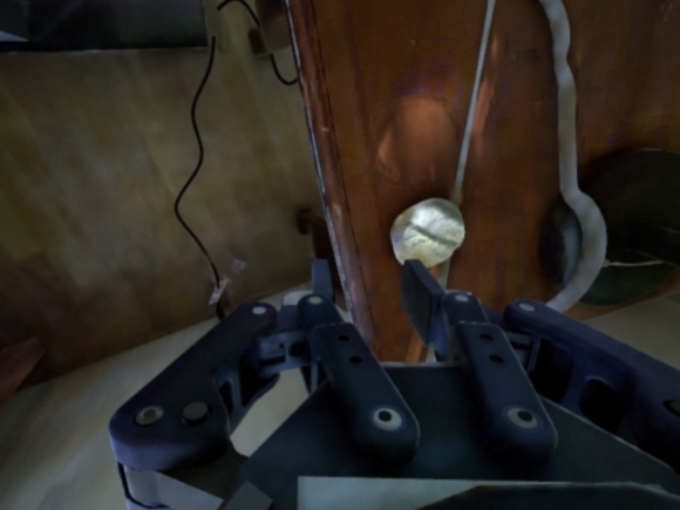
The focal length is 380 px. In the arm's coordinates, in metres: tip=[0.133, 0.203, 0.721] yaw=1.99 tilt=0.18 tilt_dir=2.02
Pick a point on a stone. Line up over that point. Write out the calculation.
Stone: at (419, 223)
Where the gripper would land: (259, 150)
Gap right in the picture ≈ 0.084 m
Gap up in the picture ≈ -0.009 m
Picture right, in the arm's axes = (cos(yaw), sin(yaw)) = (cos(1.99), sin(1.99)) = (-0.407, 0.913)
Picture up, in the arm's axes = (-sin(yaw), cos(yaw)) = (-0.913, -0.407)
Move = gap right × picture right + gap up × picture up = 0.084 × (-0.407, 0.913) + (-0.009) × (-0.913, -0.407) = (-0.026, 0.080) m
Target = tip + move = (0.133, 0.203) + (-0.026, 0.080) = (0.107, 0.283) m
Distance to move = √((-0.026)² + 0.080²) = 0.084 m
Lined up before moving (within 0.02 m)? 0.084 ≥ 0.02, so no
